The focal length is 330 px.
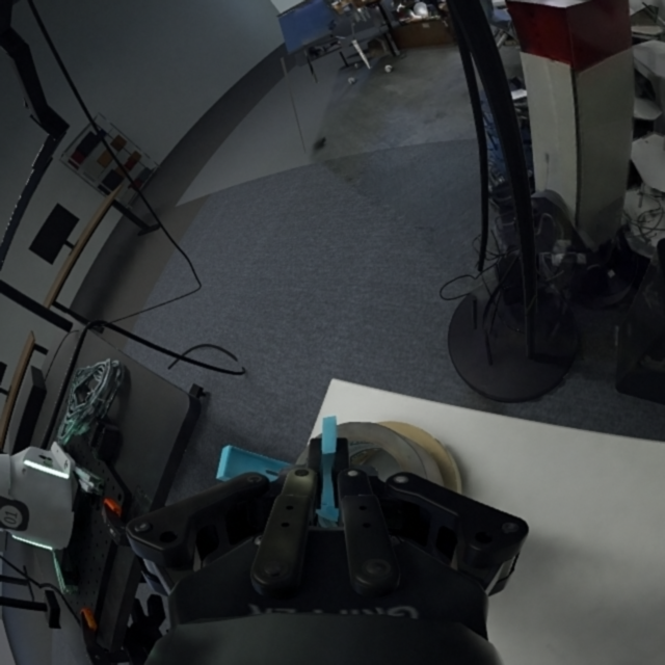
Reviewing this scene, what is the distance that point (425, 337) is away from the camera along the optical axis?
110.8cm

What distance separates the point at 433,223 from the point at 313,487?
1.375m

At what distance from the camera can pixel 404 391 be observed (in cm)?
106.1

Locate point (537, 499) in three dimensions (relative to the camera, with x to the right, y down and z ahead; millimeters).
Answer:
(152, 124, 190)

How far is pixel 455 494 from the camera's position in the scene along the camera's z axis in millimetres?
103

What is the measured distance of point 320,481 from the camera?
5.14 inches

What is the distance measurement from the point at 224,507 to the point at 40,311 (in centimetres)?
97.1

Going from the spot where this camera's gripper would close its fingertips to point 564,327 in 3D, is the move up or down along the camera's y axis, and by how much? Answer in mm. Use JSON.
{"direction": "up", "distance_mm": 80}

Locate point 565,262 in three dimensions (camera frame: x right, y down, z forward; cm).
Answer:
(74.7, -22.5, 85.7)

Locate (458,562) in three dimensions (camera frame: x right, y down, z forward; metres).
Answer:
(0.038, 0.070, 0.078)

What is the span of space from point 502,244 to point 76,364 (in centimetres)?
143.2

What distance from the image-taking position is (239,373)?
1392 millimetres

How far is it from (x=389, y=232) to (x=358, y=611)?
4.824 ft

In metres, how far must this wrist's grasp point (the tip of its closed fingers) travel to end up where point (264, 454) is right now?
1.164

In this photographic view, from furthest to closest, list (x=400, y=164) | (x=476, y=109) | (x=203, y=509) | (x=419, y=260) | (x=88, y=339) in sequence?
1. (x=400, y=164)
2. (x=419, y=260)
3. (x=88, y=339)
4. (x=476, y=109)
5. (x=203, y=509)

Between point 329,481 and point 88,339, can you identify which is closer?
point 329,481

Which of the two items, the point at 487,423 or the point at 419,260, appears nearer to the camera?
the point at 487,423

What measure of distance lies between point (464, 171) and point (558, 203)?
0.905 metres

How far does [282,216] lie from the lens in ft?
6.295

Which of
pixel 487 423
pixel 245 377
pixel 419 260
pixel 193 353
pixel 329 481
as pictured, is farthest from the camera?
pixel 193 353

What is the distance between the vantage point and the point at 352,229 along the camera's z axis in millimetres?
1542

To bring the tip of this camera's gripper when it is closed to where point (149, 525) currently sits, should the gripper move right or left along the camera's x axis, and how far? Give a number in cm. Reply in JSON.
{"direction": "left", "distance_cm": 5.6}

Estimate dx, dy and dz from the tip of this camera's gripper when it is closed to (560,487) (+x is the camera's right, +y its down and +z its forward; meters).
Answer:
(0.170, 0.049, 0.016)

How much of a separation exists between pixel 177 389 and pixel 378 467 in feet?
0.857

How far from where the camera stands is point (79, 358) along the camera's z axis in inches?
26.49

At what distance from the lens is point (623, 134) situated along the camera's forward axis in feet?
1.442

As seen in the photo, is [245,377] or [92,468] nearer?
[92,468]
